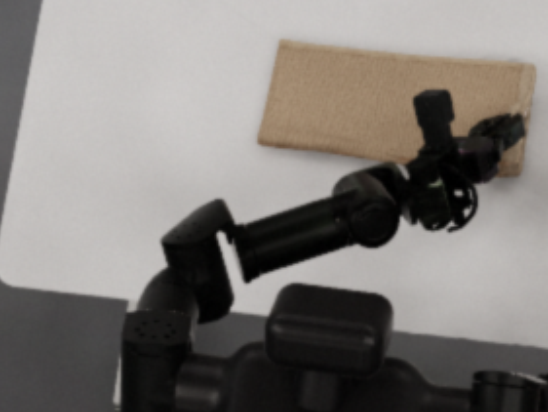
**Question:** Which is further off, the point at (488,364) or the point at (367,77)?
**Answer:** the point at (488,364)

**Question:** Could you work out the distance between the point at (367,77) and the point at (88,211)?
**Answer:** 0.46 m

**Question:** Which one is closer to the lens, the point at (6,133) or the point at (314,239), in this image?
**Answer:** the point at (314,239)

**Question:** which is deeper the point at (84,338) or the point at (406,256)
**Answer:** the point at (84,338)

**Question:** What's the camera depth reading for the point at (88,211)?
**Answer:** 4.45 m

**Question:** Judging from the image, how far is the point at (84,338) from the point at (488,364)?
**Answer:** 0.71 m

